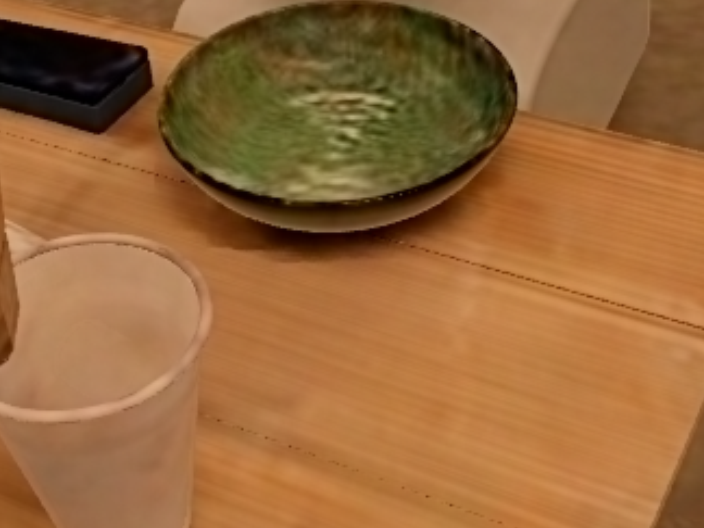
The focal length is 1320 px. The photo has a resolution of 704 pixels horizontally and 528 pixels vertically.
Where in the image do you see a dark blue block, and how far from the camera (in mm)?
(90,79), 803 mm

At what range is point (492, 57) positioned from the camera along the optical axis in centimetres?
77.1

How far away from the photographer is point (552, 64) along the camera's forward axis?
1.149 meters

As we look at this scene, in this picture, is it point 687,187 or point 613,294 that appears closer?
point 613,294

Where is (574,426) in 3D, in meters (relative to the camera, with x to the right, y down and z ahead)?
(0.103, 0.076, 0.617)

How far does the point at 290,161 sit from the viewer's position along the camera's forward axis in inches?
30.19

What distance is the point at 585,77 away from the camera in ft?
4.152

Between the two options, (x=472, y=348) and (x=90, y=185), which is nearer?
(x=472, y=348)

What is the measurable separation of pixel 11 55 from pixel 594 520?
1.560ft

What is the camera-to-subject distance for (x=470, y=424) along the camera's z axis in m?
0.621

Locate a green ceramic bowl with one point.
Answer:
(309,116)

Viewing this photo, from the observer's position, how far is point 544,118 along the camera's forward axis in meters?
0.803

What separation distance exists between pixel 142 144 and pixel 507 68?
0.225m

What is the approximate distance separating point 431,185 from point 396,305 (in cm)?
6.4

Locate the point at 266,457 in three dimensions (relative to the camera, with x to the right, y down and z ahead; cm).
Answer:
(-4.0, 9.0, 61.0)

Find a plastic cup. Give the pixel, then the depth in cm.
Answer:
(103, 335), 55.9 cm

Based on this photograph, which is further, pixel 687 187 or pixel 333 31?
pixel 333 31

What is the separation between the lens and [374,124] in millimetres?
791

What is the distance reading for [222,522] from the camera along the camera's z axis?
58.2cm

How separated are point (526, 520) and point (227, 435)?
145 mm
